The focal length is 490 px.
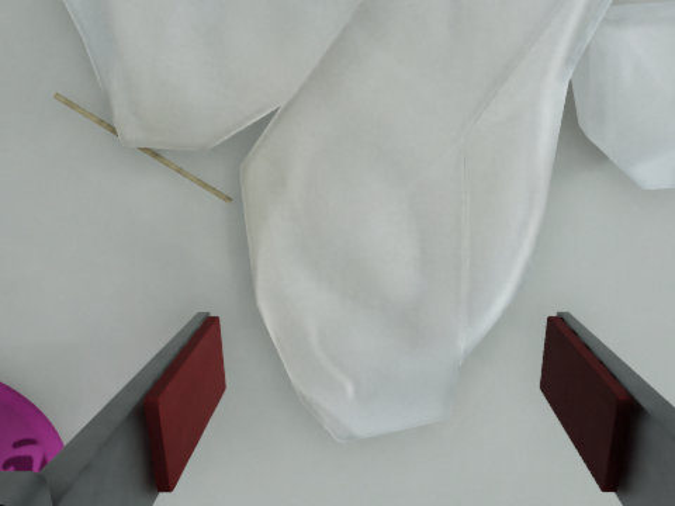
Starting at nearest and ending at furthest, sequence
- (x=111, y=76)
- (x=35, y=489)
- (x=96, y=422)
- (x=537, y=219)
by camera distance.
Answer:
(x=35, y=489), (x=96, y=422), (x=537, y=219), (x=111, y=76)

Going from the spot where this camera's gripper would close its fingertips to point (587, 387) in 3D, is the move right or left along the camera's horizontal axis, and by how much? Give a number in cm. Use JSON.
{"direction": "right", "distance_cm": 4.4}

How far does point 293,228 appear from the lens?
0.136 m

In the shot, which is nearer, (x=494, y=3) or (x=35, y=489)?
(x=35, y=489)

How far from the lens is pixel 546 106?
10.5cm

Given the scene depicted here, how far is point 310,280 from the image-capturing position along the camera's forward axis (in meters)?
0.136

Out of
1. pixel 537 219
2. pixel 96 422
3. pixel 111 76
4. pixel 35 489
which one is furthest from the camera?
pixel 111 76

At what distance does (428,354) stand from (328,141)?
65mm

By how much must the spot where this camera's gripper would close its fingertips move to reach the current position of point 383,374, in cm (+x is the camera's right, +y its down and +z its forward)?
(0.0, 0.6, -0.1)

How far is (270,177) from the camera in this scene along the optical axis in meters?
0.137

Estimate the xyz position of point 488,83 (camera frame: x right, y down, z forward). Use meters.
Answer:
(0.035, -0.039, 0.112)

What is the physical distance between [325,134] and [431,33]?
35 mm

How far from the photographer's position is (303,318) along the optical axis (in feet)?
0.454

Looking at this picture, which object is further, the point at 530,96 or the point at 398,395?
the point at 398,395

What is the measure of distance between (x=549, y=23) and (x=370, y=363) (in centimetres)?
9.6

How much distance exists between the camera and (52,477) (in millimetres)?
80

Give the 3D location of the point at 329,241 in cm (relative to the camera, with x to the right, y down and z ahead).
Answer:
(-0.2, -0.3, 13.0)

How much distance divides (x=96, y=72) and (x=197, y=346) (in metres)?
0.081

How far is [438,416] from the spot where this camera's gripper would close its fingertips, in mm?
27

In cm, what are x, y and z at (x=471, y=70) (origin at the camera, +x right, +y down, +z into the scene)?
(3.1, -4.2, 11.3)

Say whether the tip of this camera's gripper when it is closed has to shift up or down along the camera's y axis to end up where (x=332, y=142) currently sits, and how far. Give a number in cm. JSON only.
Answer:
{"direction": "up", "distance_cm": 5.7}

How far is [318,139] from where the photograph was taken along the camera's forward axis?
129 millimetres

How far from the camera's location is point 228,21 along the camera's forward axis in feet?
0.405

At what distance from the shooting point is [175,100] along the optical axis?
132mm

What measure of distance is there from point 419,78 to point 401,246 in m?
0.042

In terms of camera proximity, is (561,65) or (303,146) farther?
(303,146)

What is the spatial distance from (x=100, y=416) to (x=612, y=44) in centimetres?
13.2
